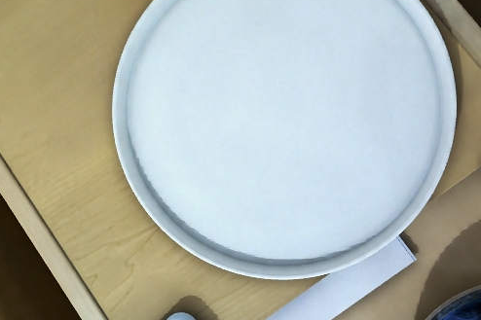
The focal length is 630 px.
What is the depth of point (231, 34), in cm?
50.9
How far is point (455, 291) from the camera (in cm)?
50.2
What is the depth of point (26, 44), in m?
0.552
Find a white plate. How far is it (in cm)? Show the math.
Location: (292, 54)
Endpoints: (112, 108), (456, 108)
Span in pixels = 456 - 112 = 344 px
True span ≈ 26.8 cm
Distance = focal length × true span / span in pixels = 630 × 26.8 / 344 = 49.1 cm
